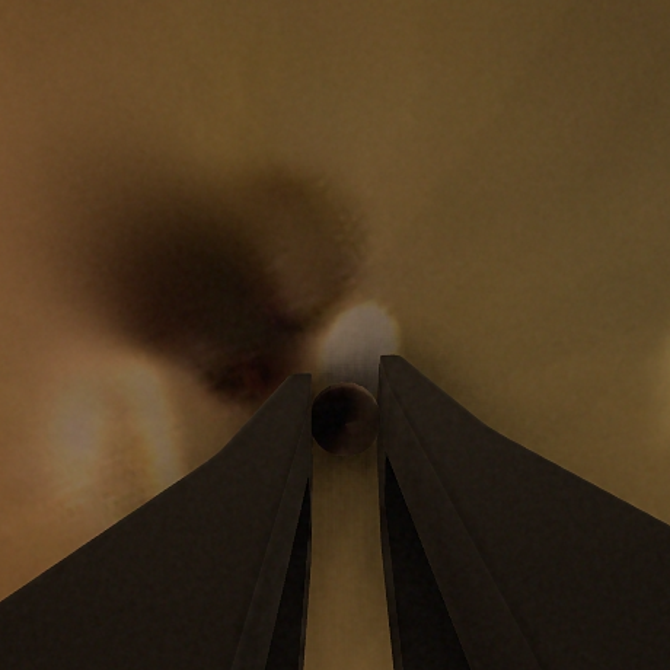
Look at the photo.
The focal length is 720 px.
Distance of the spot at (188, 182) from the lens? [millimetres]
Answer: 104 millimeters.
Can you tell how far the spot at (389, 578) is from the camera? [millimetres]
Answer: 88 millimeters.
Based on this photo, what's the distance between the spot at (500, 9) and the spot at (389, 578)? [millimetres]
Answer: 78 millimeters.
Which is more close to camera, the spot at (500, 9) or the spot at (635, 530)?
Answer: The spot at (635, 530).
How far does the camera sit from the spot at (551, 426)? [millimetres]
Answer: 110 millimeters.
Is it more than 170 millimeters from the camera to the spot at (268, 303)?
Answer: Nope.
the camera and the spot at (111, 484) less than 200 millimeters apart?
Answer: Yep.
